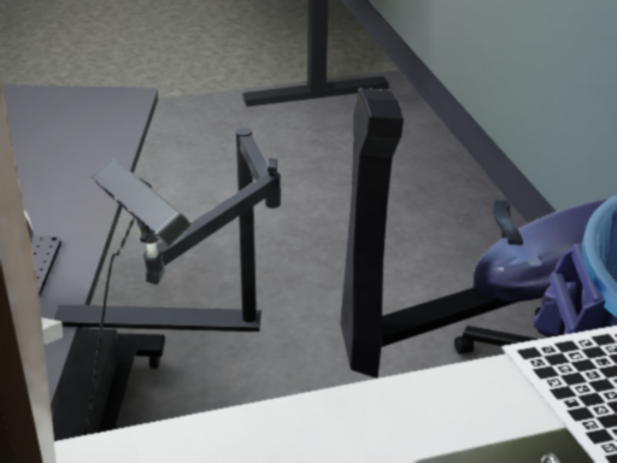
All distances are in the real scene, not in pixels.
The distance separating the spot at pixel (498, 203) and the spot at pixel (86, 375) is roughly 1.14 meters.
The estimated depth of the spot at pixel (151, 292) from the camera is 3.14 meters.
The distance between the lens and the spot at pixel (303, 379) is 2.82 meters.
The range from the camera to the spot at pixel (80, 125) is 2.37 meters.
